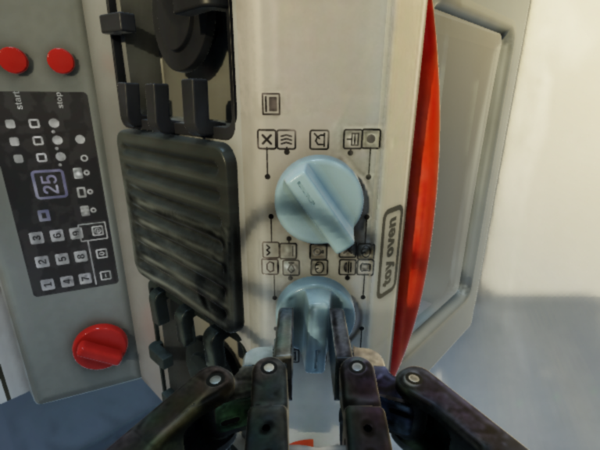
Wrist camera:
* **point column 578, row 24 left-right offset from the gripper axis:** right 10 inches
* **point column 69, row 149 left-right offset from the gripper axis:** left 7 inches
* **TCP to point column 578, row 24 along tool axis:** 10 inches
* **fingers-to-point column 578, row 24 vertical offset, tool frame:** up 6 inches
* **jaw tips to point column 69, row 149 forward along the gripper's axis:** 5 inches
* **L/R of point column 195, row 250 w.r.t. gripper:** left
